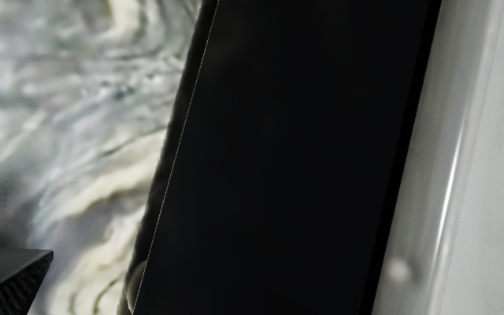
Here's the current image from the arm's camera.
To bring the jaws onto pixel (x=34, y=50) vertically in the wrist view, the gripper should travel 1.0 inches up.
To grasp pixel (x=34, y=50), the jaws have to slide left.
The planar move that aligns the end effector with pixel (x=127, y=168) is 0.5 inches to the right and 1.3 inches down.
